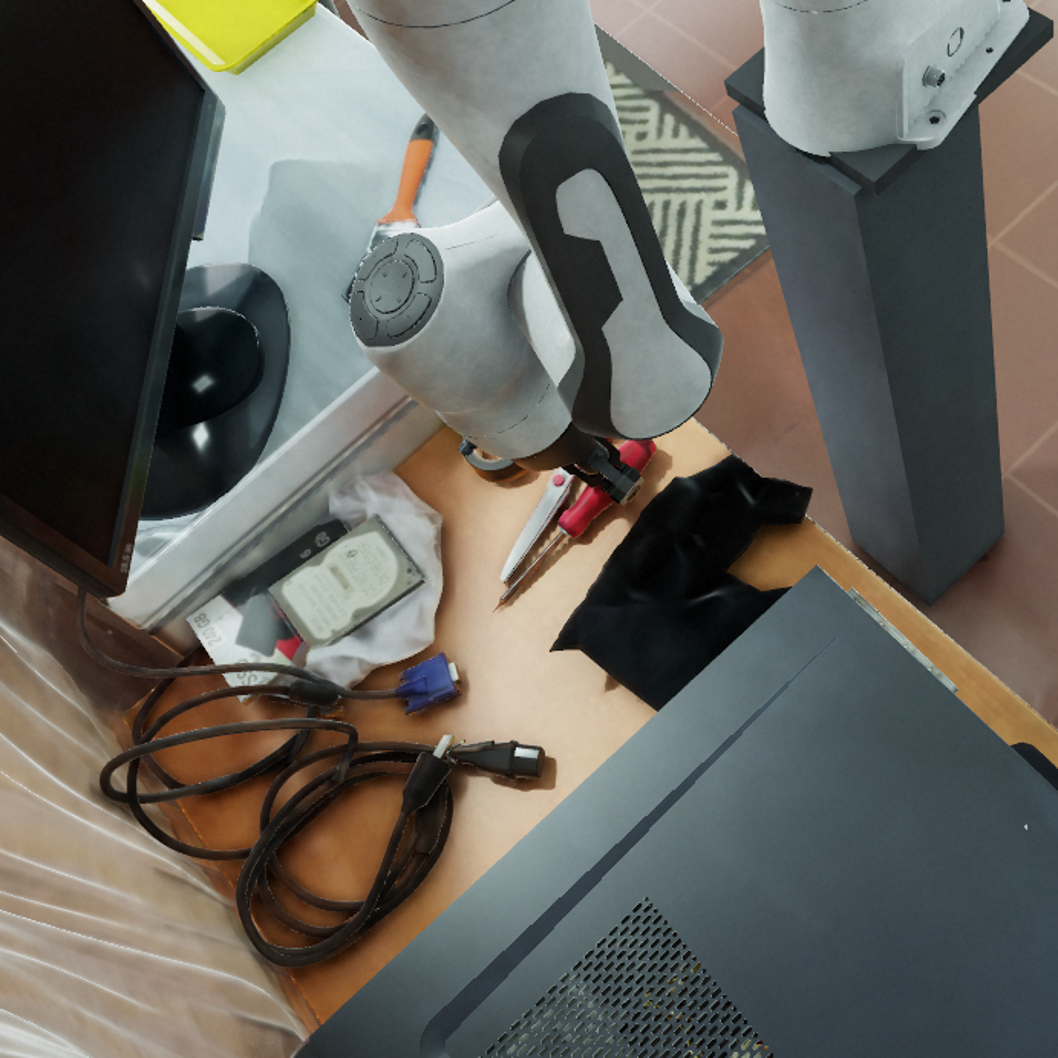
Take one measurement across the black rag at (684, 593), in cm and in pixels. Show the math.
Physical span: about 19.3 cm
Edges: (621, 684), (766, 477)
Span in pixels = sqrt((766 - 621)^2 + (684 - 477)^2) = 253 px
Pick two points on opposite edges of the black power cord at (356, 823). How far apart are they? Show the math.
Physical span: about 19.0 cm
Edges: (243, 927), (454, 735)
Span in pixels = sqrt((454 - 243)^2 + (927 - 735)^2) = 285 px
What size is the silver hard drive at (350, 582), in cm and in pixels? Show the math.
Physical span: about 9.8 cm
Edges: (290, 624), (399, 549)
Span in pixels = sqrt((399 - 290)^2 + (624 - 549)^2) = 132 px
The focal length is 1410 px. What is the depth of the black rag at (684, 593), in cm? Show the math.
Distance = focal length * physical span / span in pixels = 1410 * 19.3 / 253 = 107.6 cm
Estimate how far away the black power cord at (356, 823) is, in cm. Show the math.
Distance = focal length * physical span / span in pixels = 1410 * 19.0 / 285 = 94.0 cm
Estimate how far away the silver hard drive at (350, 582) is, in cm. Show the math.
Distance = focal length * physical span / span in pixels = 1410 * 9.8 / 132 = 104.7 cm
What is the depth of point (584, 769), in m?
1.006
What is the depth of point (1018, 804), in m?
0.748
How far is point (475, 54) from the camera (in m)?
0.636
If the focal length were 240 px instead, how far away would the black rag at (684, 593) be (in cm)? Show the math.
Distance = focal length * physical span / span in pixels = 240 * 19.3 / 253 = 18.3 cm
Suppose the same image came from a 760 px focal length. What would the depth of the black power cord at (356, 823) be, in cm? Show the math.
Distance = focal length * physical span / span in pixels = 760 * 19.0 / 285 = 50.7 cm
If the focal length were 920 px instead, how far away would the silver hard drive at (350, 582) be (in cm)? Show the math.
Distance = focal length * physical span / span in pixels = 920 * 9.8 / 132 = 68.3 cm
